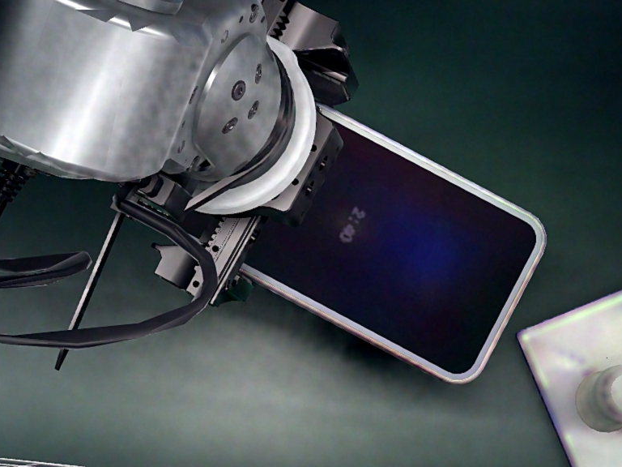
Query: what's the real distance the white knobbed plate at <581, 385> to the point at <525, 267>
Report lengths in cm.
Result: 8.2
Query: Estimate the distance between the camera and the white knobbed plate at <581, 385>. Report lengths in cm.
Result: 64.0
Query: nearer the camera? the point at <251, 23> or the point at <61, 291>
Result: point at <251, 23>
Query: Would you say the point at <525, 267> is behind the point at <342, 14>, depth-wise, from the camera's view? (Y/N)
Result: N.
